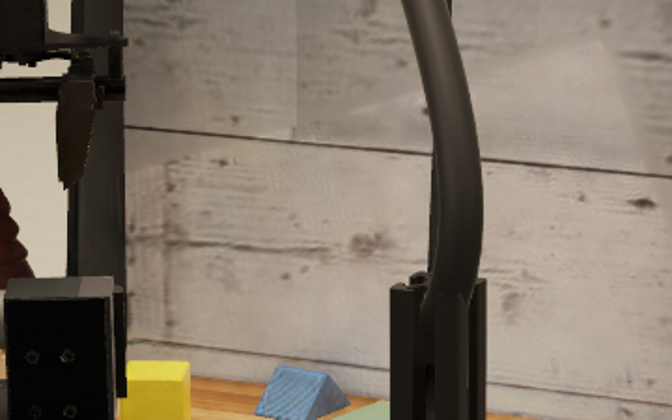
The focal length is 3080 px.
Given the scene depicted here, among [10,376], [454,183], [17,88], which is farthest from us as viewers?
[17,88]

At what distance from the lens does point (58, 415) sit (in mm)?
1052

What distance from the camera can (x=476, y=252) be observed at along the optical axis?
31.24 inches

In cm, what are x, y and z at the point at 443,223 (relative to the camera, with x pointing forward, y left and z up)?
(79.3, -2.8, -0.3)

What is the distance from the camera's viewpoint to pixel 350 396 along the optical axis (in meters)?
1.472

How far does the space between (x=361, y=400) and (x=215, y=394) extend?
71 millimetres

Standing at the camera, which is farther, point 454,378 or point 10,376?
point 10,376

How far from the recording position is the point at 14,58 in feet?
4.524

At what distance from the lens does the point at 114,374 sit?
1065 mm

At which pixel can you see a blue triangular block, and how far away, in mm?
(297, 391), 1440 mm

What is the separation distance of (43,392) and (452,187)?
0.971 ft

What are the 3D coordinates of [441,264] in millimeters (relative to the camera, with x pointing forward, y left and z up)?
(794, -27, -14)

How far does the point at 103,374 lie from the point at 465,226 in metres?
0.286

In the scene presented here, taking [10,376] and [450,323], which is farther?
[10,376]

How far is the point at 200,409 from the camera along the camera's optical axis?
1.453 meters

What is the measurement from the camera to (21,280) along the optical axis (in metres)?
1.068

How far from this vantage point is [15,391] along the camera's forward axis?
1050mm

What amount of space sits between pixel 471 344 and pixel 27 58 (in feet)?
1.983
